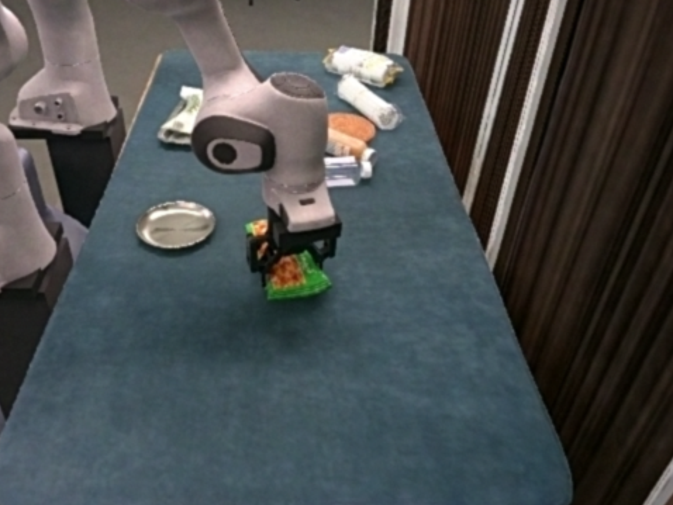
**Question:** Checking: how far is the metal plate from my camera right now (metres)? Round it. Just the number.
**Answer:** 1.1

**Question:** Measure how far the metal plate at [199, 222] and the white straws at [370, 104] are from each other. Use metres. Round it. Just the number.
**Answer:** 0.6

